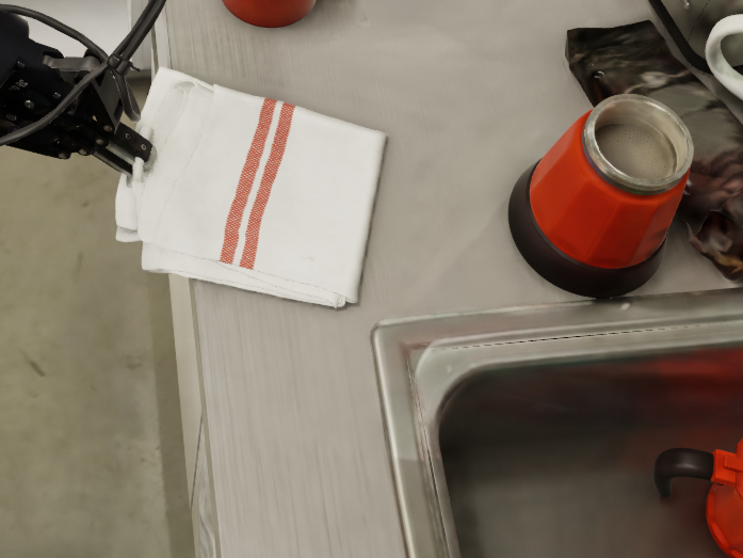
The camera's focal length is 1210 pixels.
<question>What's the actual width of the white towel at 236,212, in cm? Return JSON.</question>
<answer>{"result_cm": 17.4}</answer>
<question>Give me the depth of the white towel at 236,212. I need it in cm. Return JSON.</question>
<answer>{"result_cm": 86.1}</answer>
